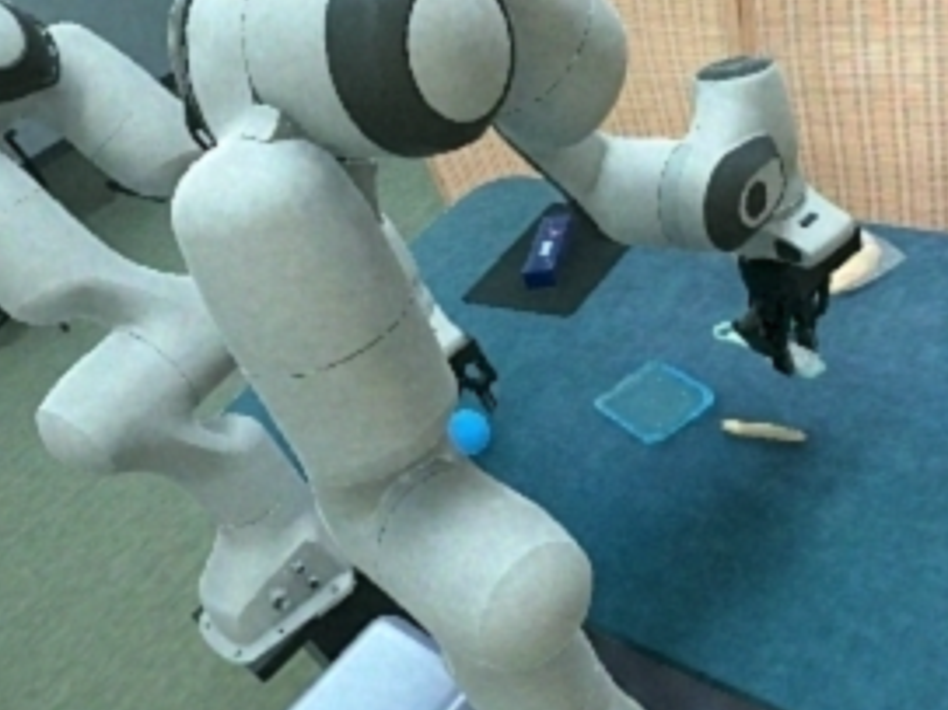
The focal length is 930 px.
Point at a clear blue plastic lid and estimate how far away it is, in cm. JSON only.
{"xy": [673, 403], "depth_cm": 122.5}
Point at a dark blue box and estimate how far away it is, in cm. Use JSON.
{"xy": [536, 271], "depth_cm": 150.8}
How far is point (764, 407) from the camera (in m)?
1.173
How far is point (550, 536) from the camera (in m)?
0.587
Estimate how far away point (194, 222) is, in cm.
46.0
